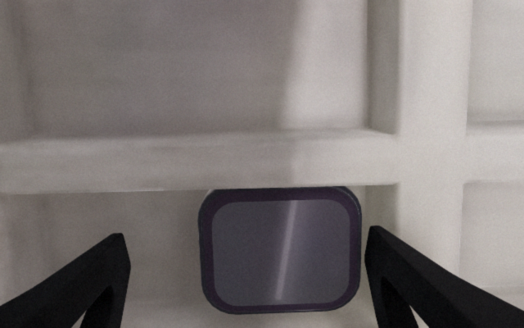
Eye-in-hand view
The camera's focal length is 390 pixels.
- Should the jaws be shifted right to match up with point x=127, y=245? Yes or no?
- no
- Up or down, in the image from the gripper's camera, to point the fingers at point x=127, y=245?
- The answer is down.
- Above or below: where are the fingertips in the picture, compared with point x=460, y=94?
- The fingertips appear below point x=460, y=94 in the picture.
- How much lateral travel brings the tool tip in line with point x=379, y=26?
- Roughly 0.040 meters right.
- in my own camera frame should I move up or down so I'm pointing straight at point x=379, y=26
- Up, toward point x=379, y=26.
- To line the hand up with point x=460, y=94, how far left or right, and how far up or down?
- Move the gripper 0.057 meters right and 0.044 meters up.
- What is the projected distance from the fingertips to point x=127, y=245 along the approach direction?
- 0.012 meters along the approach axis.
